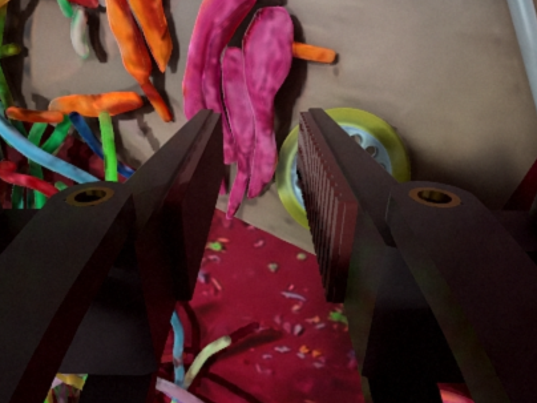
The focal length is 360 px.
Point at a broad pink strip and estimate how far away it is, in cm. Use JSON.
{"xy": [273, 60], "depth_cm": 16.4}
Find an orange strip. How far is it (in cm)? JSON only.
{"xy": [121, 23], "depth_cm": 18.1}
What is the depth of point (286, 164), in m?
0.188
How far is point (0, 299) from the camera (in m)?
0.030
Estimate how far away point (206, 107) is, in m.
0.182
